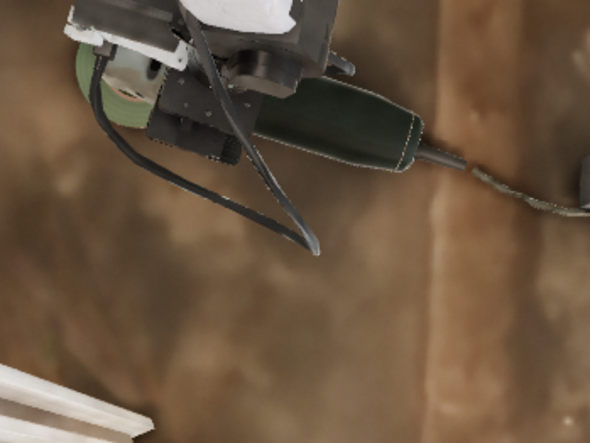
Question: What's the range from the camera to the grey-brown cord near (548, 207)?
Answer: approximately 734 millimetres

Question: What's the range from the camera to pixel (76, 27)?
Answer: approximately 591 millimetres

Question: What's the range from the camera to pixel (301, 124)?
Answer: approximately 702 millimetres

